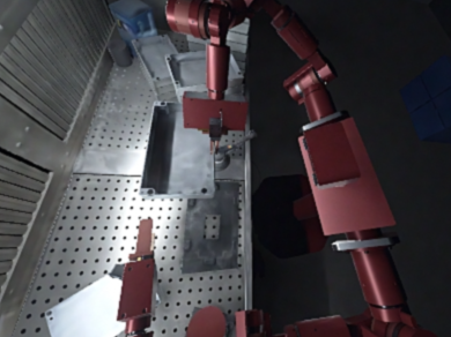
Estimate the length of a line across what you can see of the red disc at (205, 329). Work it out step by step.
Physical span: about 12.1 cm
Edges: (187, 329), (225, 329)
Span in pixels = 225 - 187 = 38 px
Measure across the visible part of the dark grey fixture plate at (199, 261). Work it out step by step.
Physical span: about 20.6 cm
Edges: (185, 227), (237, 228)
Span in pixels = sqrt((237 - 185)^2 + (228 - 227)^2) = 52 px
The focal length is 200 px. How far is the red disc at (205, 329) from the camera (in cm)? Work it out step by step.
Depth = focal length * physical span / span in pixels = 200 * 12.1 / 38 = 63.7 cm
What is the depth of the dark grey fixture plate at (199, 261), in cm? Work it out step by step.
Depth = focal length * physical span / span in pixels = 200 * 20.6 / 52 = 79.2 cm
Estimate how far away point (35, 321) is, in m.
0.596
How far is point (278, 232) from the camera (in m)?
1.385
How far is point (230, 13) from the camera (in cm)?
43.2
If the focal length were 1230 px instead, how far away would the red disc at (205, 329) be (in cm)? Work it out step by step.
Depth = focal length * physical span / span in pixels = 1230 * 12.1 / 38 = 391.7 cm
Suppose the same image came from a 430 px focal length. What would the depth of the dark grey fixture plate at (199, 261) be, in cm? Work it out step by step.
Depth = focal length * physical span / span in pixels = 430 * 20.6 / 52 = 170.3 cm
